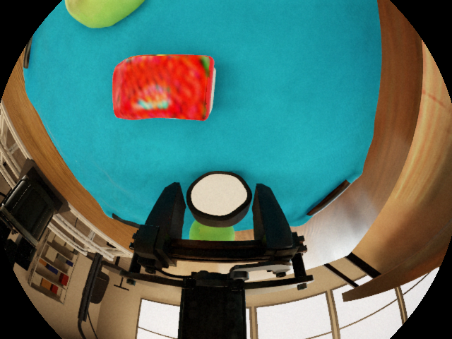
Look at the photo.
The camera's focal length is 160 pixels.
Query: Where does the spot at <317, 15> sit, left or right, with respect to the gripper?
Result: Right.
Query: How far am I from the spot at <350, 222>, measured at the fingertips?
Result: Roughly 0.223 m.
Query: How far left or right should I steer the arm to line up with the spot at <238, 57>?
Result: 0.012 m right.
